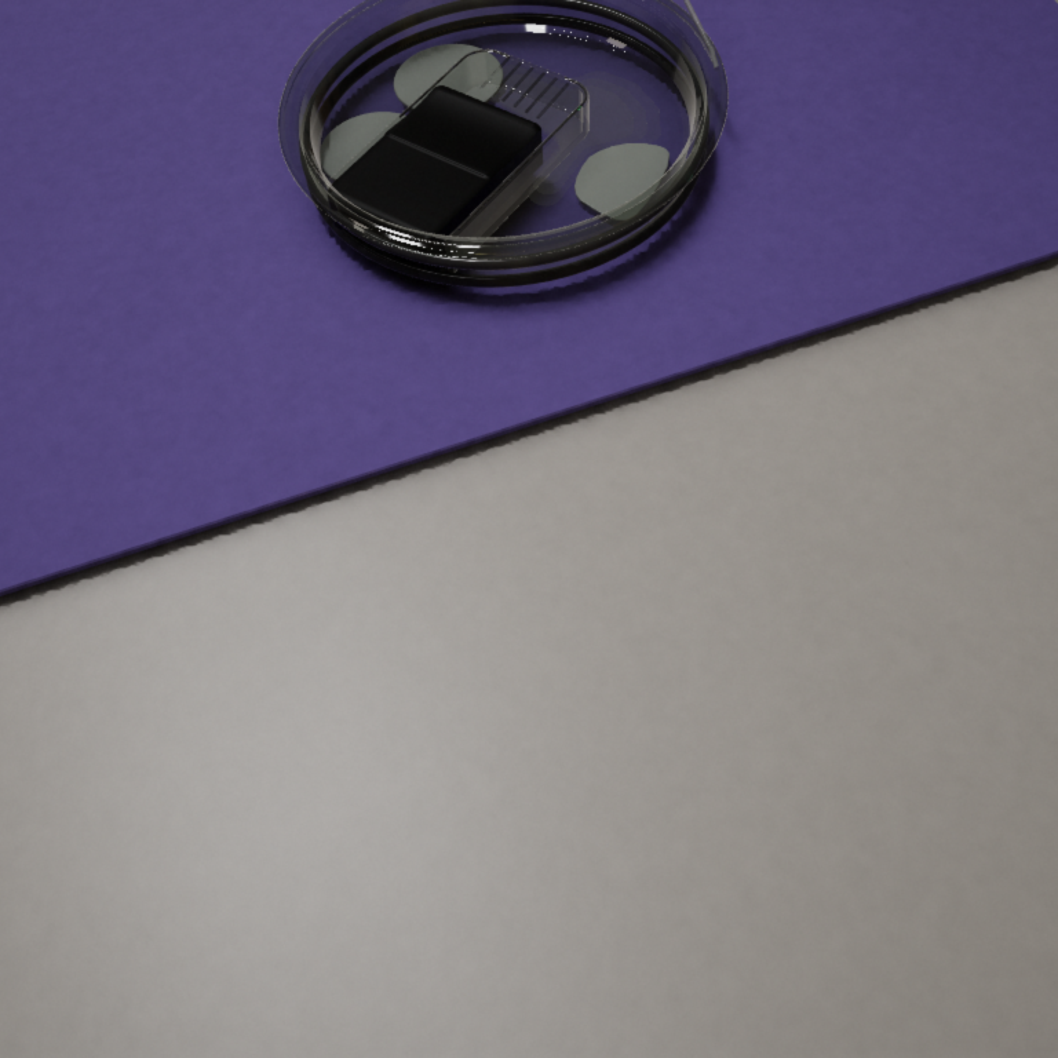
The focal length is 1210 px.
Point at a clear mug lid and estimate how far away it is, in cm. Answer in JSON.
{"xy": [460, 171], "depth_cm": 21.4}
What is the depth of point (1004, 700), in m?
0.17
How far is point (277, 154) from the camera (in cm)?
23.9
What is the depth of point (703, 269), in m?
0.21
